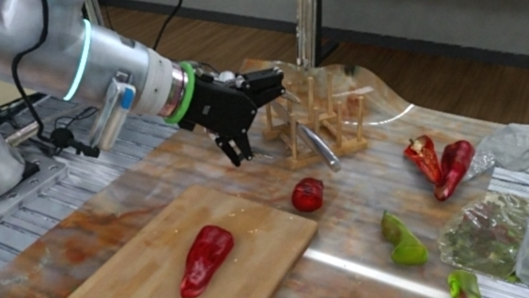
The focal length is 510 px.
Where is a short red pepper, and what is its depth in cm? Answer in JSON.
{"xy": [308, 199], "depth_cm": 80.2}
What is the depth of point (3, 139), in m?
0.88
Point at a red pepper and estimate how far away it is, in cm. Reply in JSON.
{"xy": [209, 239], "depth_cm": 72.2}
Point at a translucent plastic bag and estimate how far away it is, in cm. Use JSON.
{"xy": [514, 149], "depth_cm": 86.2}
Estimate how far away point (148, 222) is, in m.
0.82
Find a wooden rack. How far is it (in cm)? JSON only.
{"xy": [345, 149], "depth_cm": 94.3}
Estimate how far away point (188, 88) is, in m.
0.68
